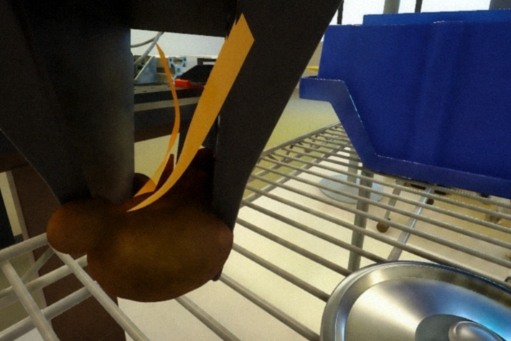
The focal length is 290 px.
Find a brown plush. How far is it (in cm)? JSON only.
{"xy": [128, 250], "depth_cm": 5.5}
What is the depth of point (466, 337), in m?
0.092
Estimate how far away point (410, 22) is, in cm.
23.6
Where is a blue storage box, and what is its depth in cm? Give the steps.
Position in the image: (494, 108)
Opposite edges: (468, 10), (468, 190)
Size in pixels = 190 - 10 = 180 px
Real size ≈ 13.7 cm
Distance from the camera = focal length · real size / size in pixels = 290 · 13.7 / 180 = 22.1 cm
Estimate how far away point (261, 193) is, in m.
0.219
